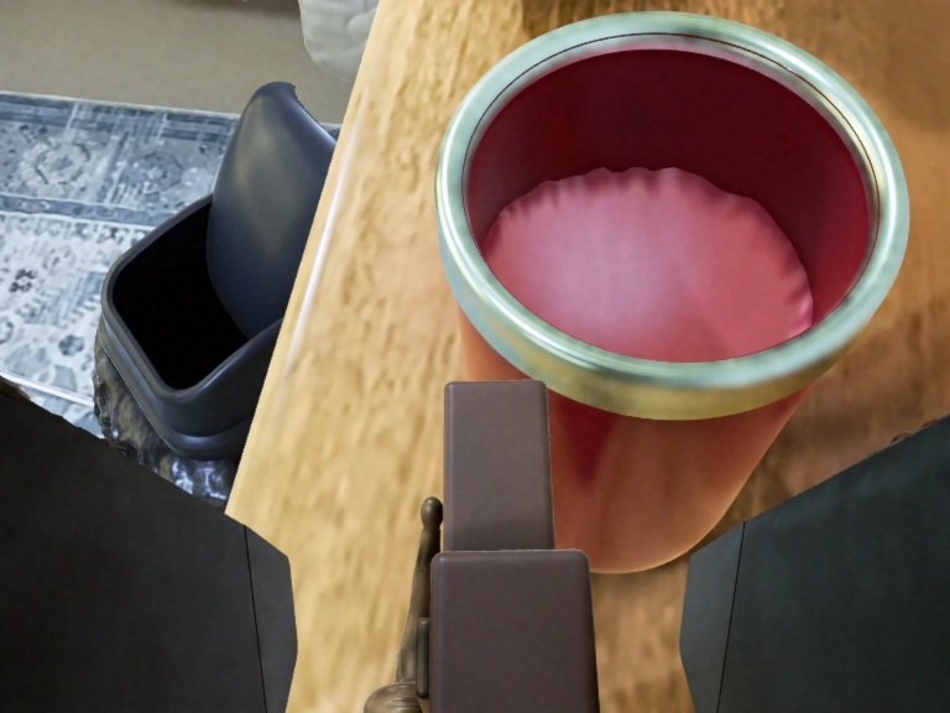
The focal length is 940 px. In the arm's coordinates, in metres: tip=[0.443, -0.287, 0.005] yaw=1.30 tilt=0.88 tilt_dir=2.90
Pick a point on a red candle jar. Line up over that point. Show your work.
Red candle jar: at (653, 150)
Where the gripper would land: (488, 563)
Offset right in the picture: about 0.033 m
Offset up in the picture: about 0.098 m
Picture right, in the arm's axes = (cos(yaw), sin(yaw)) = (cos(1.30), sin(1.30)) = (0.267, 0.964)
Picture up, in the arm's axes = (-sin(yaw), cos(yaw)) = (-0.964, 0.267)
Move = offset right * picture right + offset up * picture up = 0.033 * (0.267, 0.964) + 0.098 * (-0.964, 0.267) = (-0.086, 0.058) m
Goal = tip + move = (0.443, -0.287) + (-0.086, 0.058) = (0.357, -0.229) m
Length of the move = sqrt((-0.086)^2 + 0.058^2) = 0.104 m
Lined up before the move (within 0.02 m)? 0.104 >= 0.02, so no
